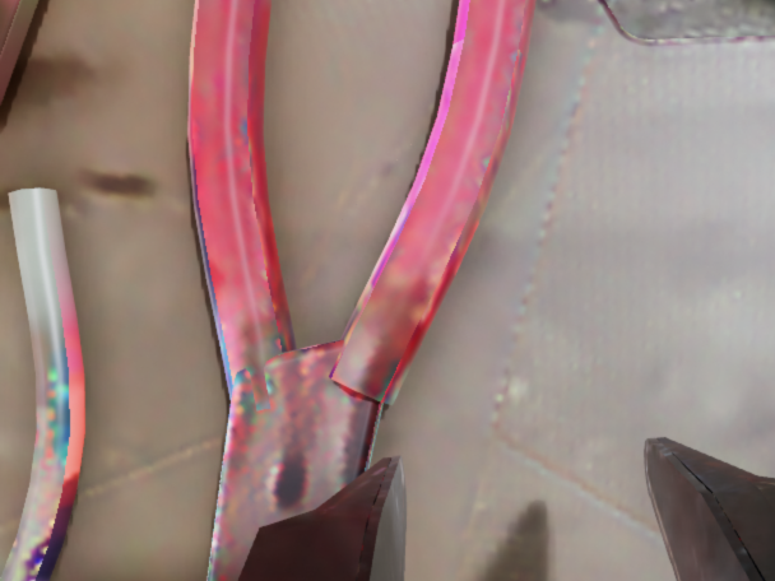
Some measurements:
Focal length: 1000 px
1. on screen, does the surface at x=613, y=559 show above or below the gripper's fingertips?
below
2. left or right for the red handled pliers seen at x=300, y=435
left
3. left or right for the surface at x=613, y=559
right
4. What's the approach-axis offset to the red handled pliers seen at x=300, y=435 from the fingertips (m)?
0.032m
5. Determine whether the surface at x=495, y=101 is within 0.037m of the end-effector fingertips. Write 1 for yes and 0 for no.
0
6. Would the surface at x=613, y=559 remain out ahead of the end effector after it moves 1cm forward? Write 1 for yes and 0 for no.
1
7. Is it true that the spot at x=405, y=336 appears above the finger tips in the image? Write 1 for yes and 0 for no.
1
